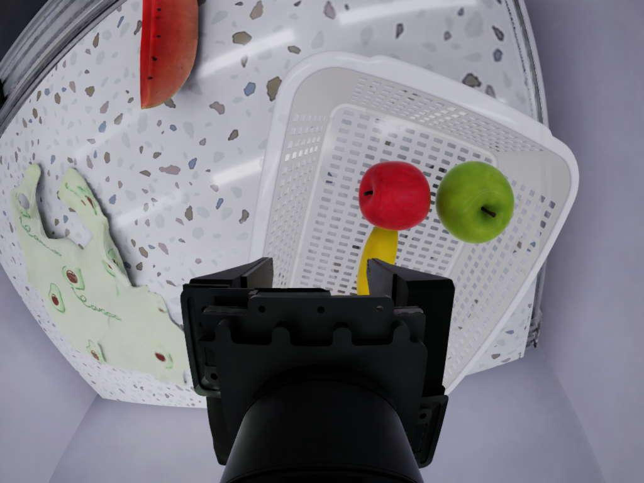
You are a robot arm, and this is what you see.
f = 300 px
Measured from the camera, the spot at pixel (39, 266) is 0.39 metres away.
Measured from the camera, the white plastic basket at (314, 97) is 0.21 metres away.
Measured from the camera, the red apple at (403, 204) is 0.24 metres away.
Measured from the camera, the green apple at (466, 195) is 0.24 metres away.
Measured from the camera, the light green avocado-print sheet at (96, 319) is 0.43 metres away.
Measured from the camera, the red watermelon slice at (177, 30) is 0.21 metres away.
